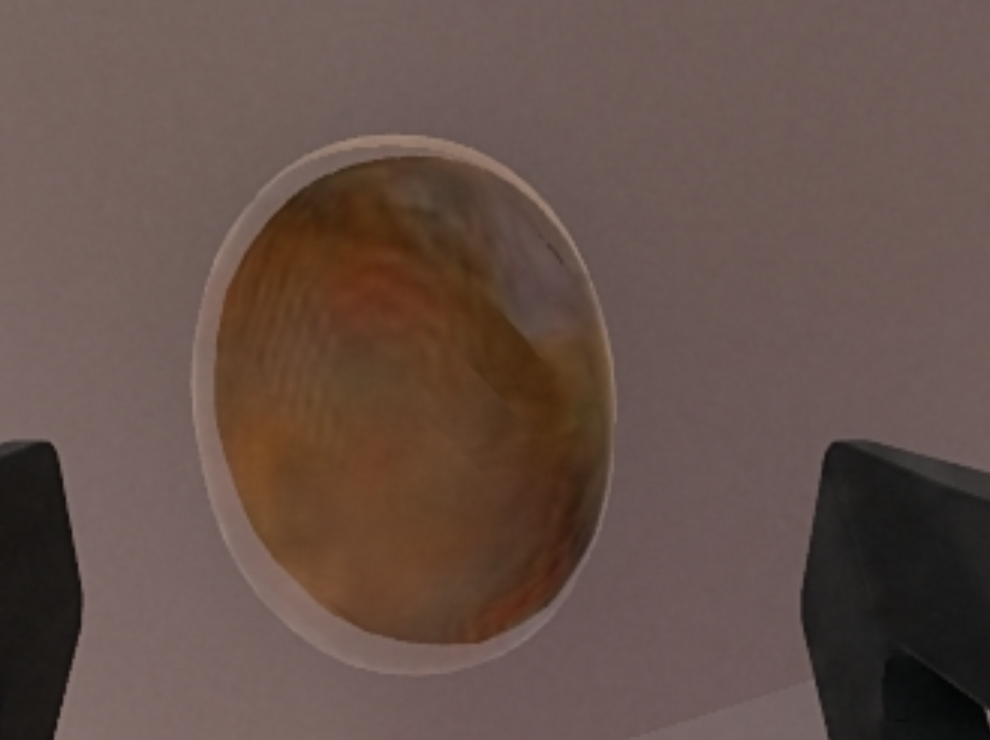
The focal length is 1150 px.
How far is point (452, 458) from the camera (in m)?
0.081
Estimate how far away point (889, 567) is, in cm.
6.4
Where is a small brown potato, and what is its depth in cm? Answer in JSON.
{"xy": [365, 413], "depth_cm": 8.0}
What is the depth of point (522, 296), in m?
0.080
